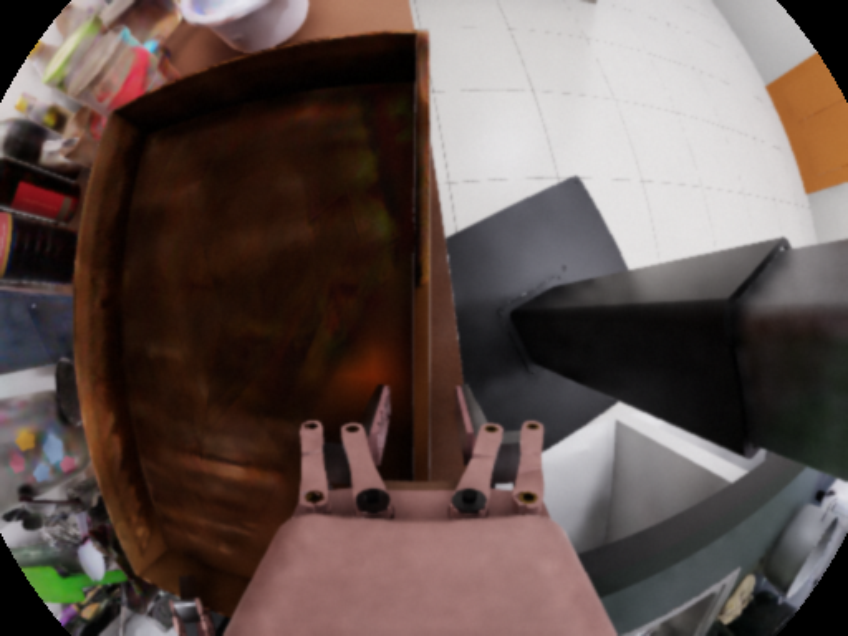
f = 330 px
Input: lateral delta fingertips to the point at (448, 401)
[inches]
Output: Around 0.9 in right.
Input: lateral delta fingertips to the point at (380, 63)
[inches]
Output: Around 1.5 in left.
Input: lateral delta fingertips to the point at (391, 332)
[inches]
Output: Around 0.9 in left.
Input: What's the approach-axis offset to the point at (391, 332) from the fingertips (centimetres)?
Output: About 6.2 cm.
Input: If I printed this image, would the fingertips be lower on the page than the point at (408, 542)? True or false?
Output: False.
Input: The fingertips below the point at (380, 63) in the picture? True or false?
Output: True.
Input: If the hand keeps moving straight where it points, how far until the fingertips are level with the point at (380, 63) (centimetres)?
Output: The point at (380, 63): 7.5 cm.
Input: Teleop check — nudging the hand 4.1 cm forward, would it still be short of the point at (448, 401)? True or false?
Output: true
